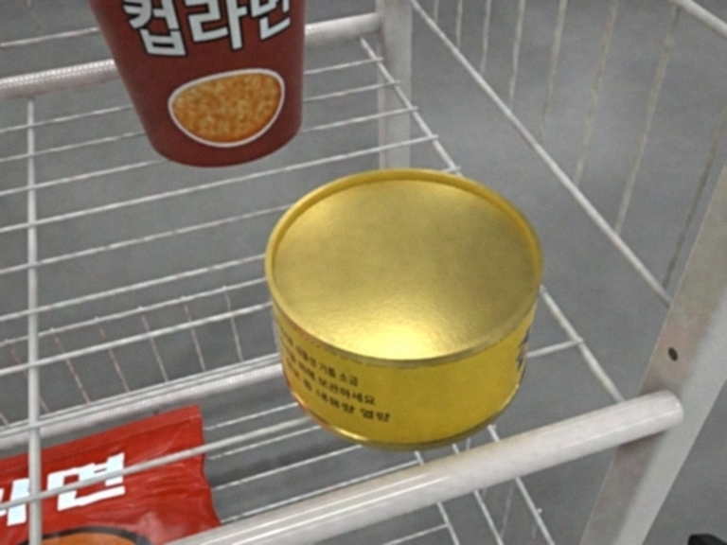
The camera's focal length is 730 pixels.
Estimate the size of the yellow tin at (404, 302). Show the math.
Physical size ~ 8.4 cm
Opposite edges: (404, 168), (404, 452)
Apparent size = 452 - 168 = 284 px
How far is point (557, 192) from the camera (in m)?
0.785
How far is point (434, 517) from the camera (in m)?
0.529
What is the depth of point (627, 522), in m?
0.249
